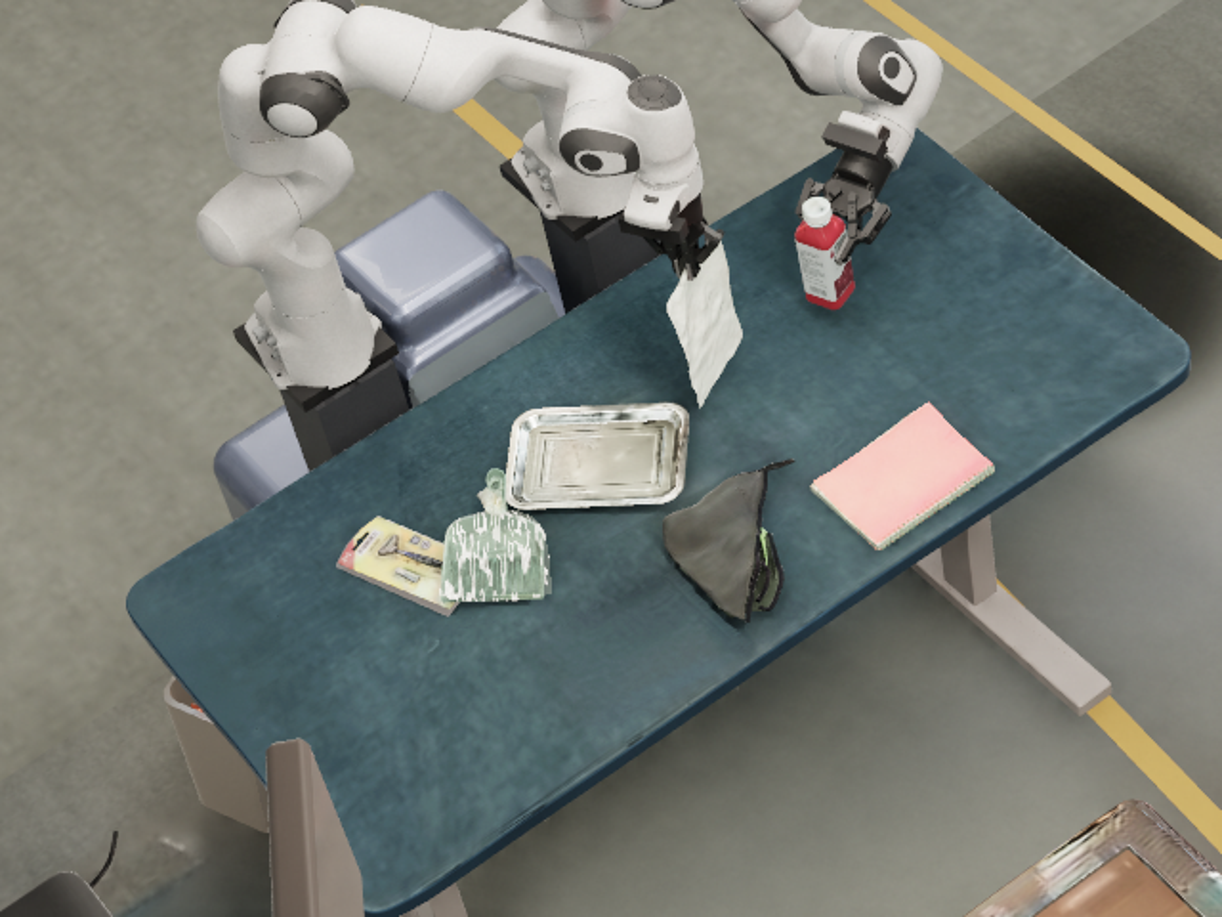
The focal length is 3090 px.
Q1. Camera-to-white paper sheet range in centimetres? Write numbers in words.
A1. Four hundred thirty-eight centimetres

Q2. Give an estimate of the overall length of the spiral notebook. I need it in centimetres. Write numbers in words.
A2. Twenty-one centimetres

